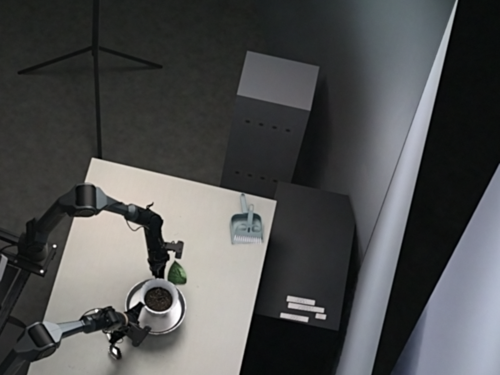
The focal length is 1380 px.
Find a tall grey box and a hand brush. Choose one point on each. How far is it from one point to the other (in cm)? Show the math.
Tall grey box: at (274, 110), depth ≈ 499.8 cm
Hand brush: at (248, 234), depth ≈ 470.9 cm
Gap across the image ≈ 46.3 cm
Depth gap = 499.8 - 470.9 = 28.9 cm
Total distance = √(gap across the image² + depth gap²) = √(46.3² + 28.9²) = 54.6 cm
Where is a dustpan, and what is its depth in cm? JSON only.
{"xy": [238, 217], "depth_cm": 474.3}
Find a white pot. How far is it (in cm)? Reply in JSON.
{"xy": [166, 285], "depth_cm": 446.5}
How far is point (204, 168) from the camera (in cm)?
571.6
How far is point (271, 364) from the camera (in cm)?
511.6
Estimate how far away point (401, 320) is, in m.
5.457
